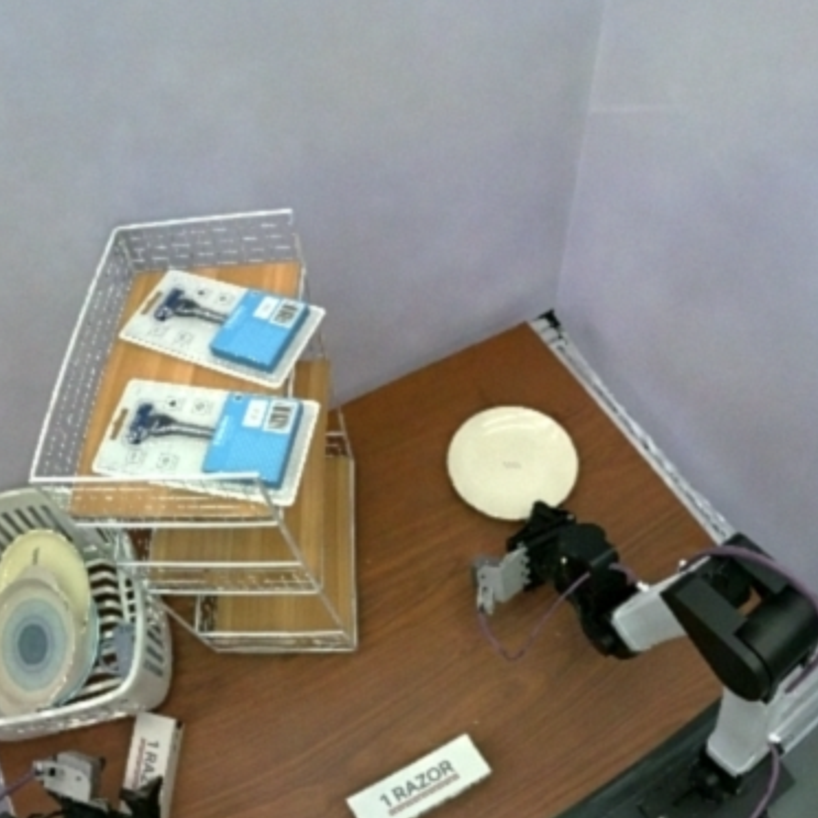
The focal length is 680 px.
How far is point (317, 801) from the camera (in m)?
0.71
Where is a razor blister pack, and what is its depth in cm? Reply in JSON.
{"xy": [192, 330], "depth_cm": 62.4}
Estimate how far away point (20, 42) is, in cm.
44.2
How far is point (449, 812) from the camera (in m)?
0.71
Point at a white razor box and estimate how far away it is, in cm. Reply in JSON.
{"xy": [421, 779], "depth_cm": 68.1}
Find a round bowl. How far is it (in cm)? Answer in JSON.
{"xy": [25, 608], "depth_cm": 76.1}
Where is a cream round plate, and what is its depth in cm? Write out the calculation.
Position in the image: (513, 471)
Endpoints: (448, 462), (578, 462)
Apparent span = 578 - 448 = 130 px
True span ~ 19.7 cm
Distance from the camera = focal length * true span / apparent span = 680 * 19.7 / 130 = 103.0 cm
